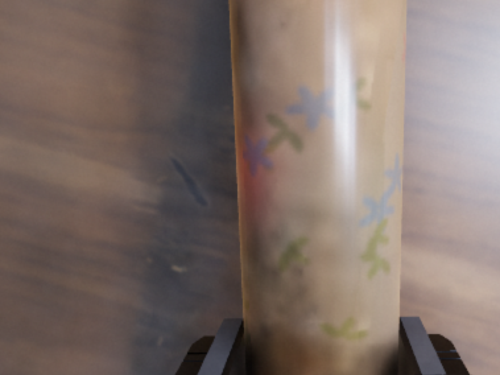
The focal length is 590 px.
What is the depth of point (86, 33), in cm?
17.7
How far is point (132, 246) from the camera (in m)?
0.193
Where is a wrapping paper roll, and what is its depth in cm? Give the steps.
Position in the image: (331, 367)
Edges: (235, 118), (403, 118)
Size in pixels = 403 - 235 = 168 px
True size ≈ 3.6 cm
Depth = focal length · true size / size in pixels = 590 · 3.6 / 168 = 12.6 cm
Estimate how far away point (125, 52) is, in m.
0.179
